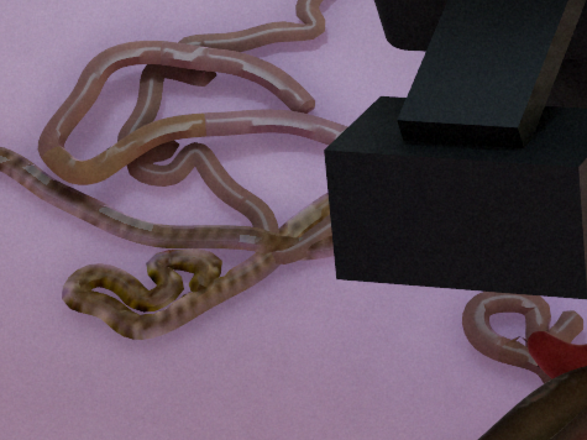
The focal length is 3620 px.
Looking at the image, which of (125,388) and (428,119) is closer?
(428,119)

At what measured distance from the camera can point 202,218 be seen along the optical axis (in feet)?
2.565

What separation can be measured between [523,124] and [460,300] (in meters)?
0.213

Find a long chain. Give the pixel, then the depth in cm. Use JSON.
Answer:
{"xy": [90, 84], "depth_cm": 78.9}

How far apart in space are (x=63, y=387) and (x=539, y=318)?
0.102m

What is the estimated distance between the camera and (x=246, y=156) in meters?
0.787

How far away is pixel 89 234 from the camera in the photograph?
2.568ft

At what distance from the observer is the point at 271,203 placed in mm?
782

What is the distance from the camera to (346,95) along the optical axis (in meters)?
0.792

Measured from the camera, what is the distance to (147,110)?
791mm

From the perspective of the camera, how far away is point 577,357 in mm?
680

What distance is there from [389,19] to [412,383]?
145 millimetres

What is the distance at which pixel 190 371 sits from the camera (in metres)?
0.766

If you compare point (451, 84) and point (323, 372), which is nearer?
point (451, 84)

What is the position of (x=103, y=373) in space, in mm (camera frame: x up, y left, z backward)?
(-33, 40, -768)

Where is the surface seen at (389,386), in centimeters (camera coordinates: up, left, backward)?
(-3.5, -2.0, -76.0)

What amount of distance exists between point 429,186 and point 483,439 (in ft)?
0.402
